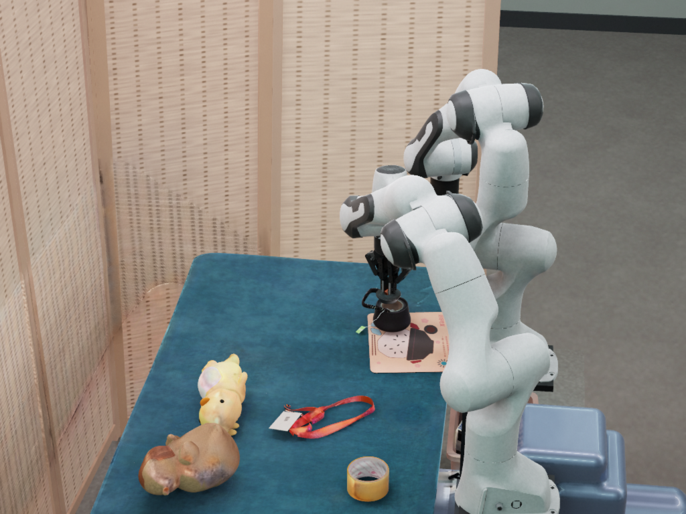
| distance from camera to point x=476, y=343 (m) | 3.06 |
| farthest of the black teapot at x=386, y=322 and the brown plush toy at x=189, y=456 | black teapot |
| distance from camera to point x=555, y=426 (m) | 3.47 |
